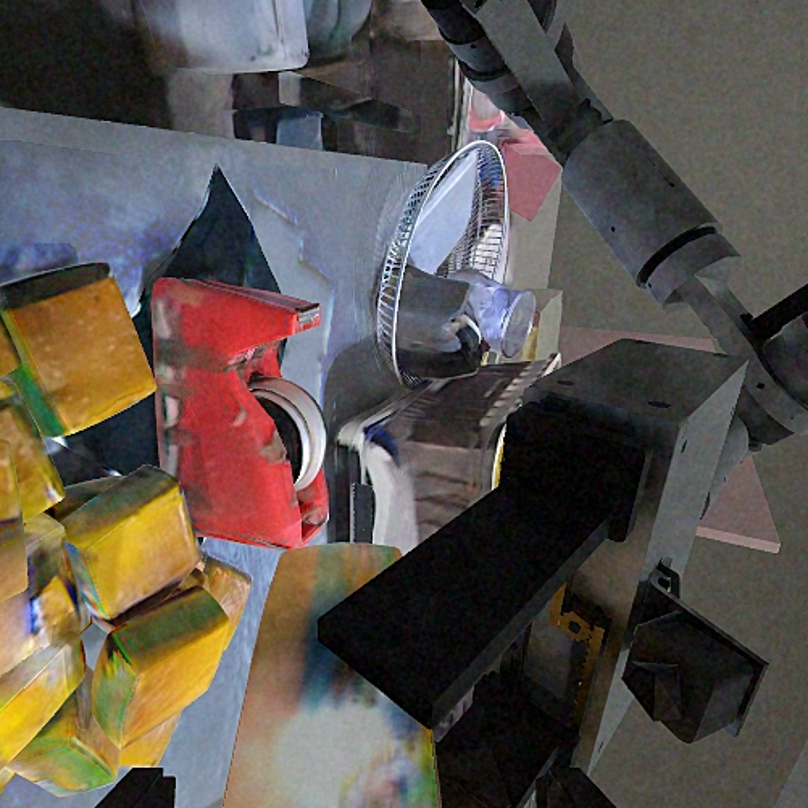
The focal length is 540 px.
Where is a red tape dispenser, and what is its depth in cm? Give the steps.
Pixel: (237, 478)
Endpoints: (234, 285), (245, 545)
Size in pixels = sqrt((245 - 234)**2 + (545 - 285)**2) = 260 px
Real size ~ 19.3 cm
Depth = focal length * real size / size in pixels = 540 * 19.3 / 260 = 40.1 cm
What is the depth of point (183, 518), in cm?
35.5
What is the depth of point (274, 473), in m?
0.39
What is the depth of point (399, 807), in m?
0.08
